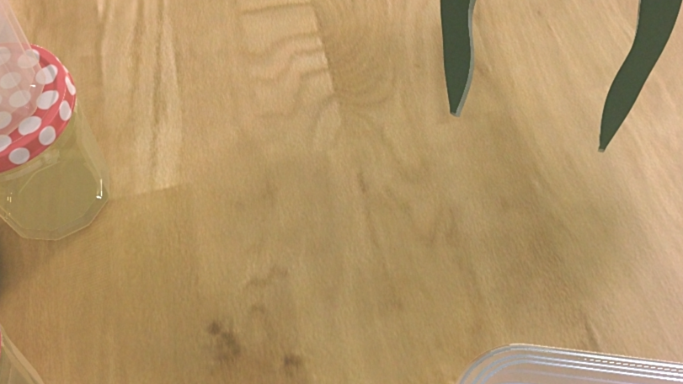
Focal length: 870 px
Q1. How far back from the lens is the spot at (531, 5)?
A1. Approximately 59.3 centimeters.

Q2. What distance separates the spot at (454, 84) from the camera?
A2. The camera is 44.7 centimeters from the spot at (454, 84).

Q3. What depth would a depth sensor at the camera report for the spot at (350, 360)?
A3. It's 46.9 centimeters away.

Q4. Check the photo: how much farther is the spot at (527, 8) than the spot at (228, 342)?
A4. Something like 10.9 centimeters.

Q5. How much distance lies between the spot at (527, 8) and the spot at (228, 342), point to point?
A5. I get 30.2 centimeters.

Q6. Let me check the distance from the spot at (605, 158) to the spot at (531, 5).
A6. Estimated: 13.4 centimeters.

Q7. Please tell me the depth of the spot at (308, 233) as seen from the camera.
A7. 51.6 centimeters or so.

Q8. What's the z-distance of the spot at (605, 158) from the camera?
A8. Close to 51.9 centimeters.

